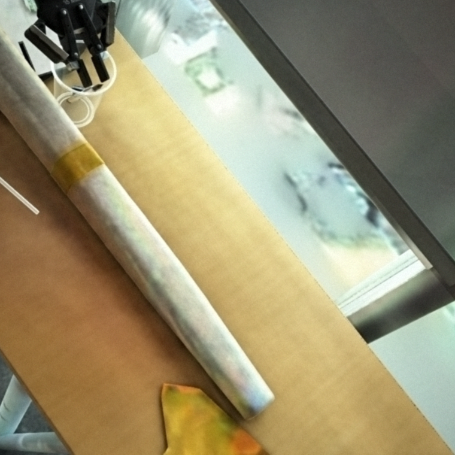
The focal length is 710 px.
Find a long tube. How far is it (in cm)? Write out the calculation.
Location: (216, 355)
Edges: (79, 210), (117, 180)
Size in pixels = sqrt((117 - 79)**2 + (210 - 180)**2) = 48 px
True size ~ 7.2 cm
Distance = focal length * true size / size in pixels = 710 * 7.2 / 48 = 106.5 cm
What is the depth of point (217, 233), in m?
1.109
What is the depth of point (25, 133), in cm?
103.6
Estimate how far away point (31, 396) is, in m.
0.937
